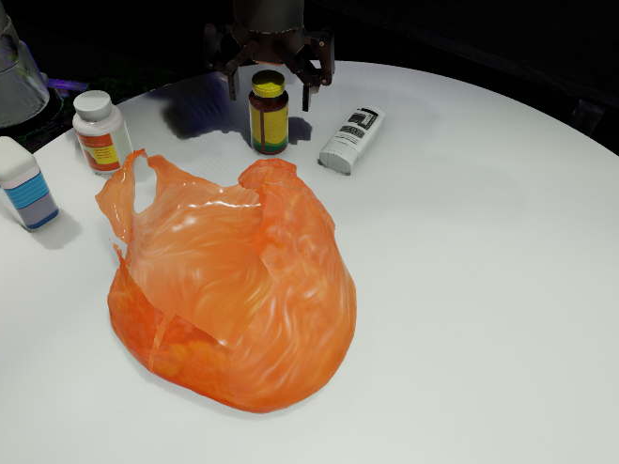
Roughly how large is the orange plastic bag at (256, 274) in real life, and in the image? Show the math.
True size ≈ 21.3 cm
Endpoints: (109, 292), (345, 264)
Size in the image = √((345 − 109)² + (292 − 264)²) = 238 px
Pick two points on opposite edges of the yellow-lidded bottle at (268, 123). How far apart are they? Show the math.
True size ≈ 4.9 cm
Endpoints: (249, 123), (288, 123)
Size in the image = 288 − 249 = 39 px
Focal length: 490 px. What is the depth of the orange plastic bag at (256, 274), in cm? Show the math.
Distance = focal length × true size / size in the image = 490 × 21.3 / 238 = 43.9 cm
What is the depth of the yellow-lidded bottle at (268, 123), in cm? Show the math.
Distance = focal length × true size / size in the image = 490 × 4.9 / 39 = 61.6 cm
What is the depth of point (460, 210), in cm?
60.5
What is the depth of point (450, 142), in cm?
69.6
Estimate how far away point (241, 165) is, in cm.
64.1
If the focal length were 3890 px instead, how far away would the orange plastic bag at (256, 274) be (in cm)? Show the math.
Distance = focal length × true size / size in the image = 3890 × 21.3 / 238 = 348.1 cm
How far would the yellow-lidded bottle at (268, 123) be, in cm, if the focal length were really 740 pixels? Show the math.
Distance = focal length × true size / size in the image = 740 × 4.9 / 39 = 93.0 cm
